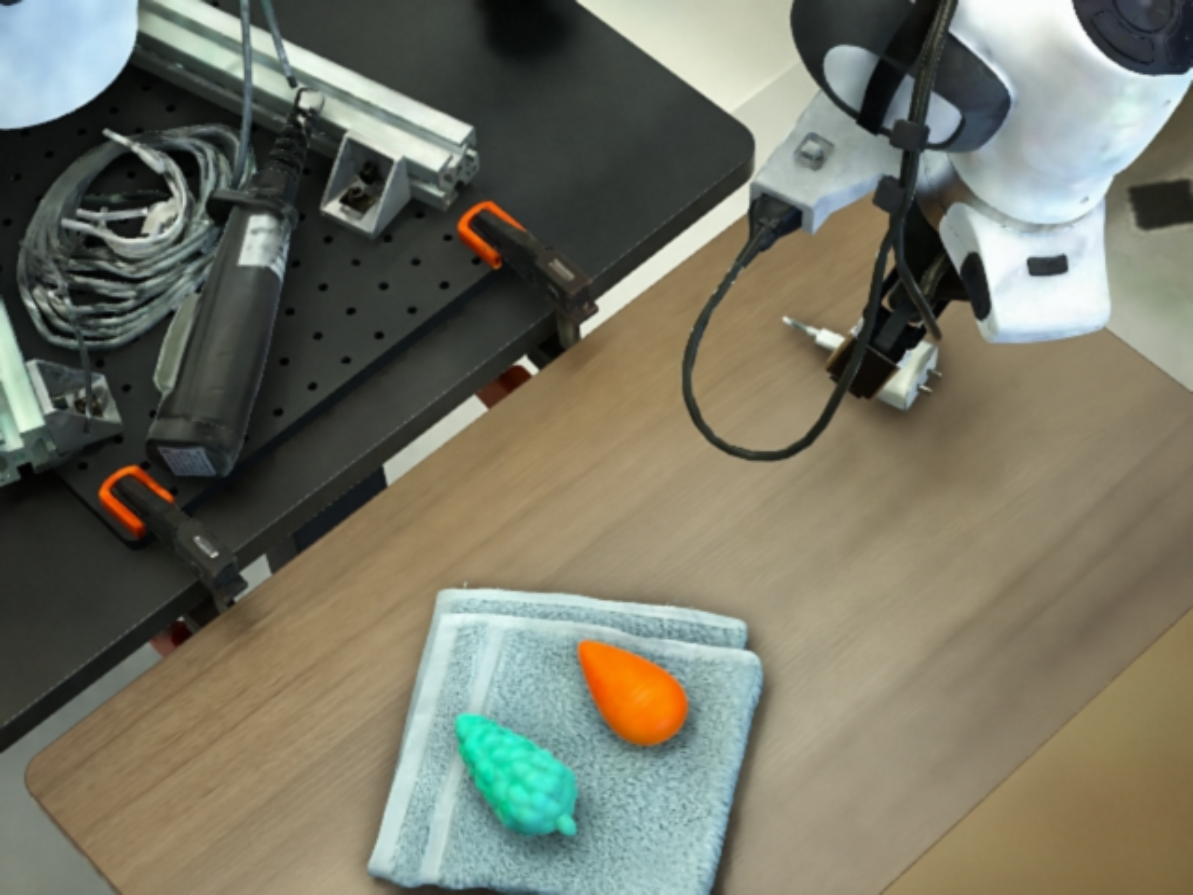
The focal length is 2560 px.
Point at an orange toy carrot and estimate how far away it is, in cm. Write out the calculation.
Pixel: (638, 720)
Opposite edges: (583, 674), (681, 723)
Size in the image = sqrt((681 - 583)^2 + (723 - 674)^2) = 110 px
Real size ≈ 6.0 cm
Depth = focal length * real size / size in the image = 2560 * 6.0 / 110 = 139.6 cm
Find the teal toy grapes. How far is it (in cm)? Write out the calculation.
Pixel: (528, 806)
Opposite edges: (458, 747), (570, 816)
Size in the image = sqrt((570 - 458)^2 + (816 - 747)^2) = 132 px
Real size ≈ 7.0 cm
Depth = focal length * real size / size in the image = 2560 * 7.0 / 132 = 135.8 cm
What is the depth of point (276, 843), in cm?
132.0
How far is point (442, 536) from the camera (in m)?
1.421
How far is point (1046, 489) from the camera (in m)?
1.421
